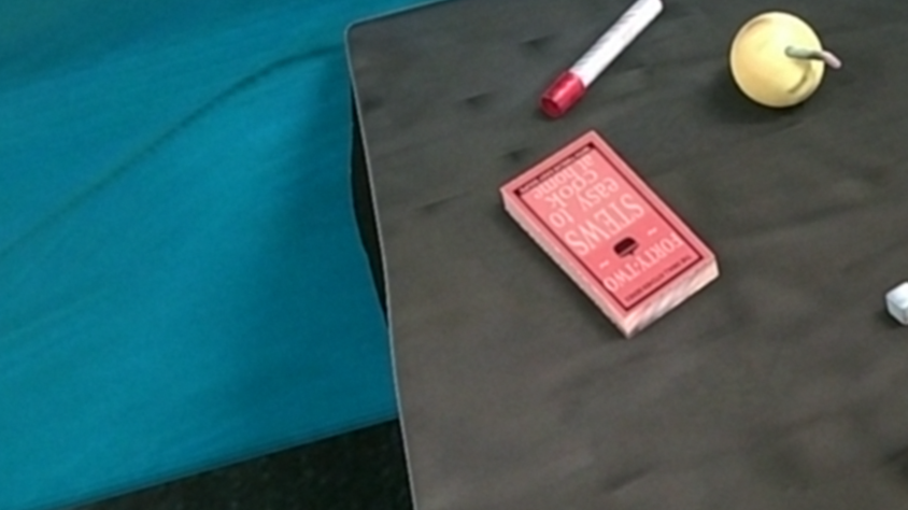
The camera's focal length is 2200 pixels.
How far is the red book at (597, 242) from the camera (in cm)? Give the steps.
Actual size ≈ 8.2 cm
Edge pixels: (567, 272), (651, 191)
Size in the image = √((651 − 567)² + (272 − 191)²) = 117 px
Depth = focal length × actual size ÷ size in the image = 2200 × 8.2 ÷ 117 = 154.2 cm
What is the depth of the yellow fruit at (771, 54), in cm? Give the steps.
Actual size ≈ 6.6 cm
Edge pixels: (744, 25), (809, 94)
Size in the image = √((809 − 744)² + (94 − 25)²) = 95 px
Depth = focal length × actual size ÷ size in the image = 2200 × 6.6 ÷ 95 = 152.8 cm
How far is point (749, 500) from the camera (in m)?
1.32
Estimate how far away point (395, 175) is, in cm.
160.5
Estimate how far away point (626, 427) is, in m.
1.38
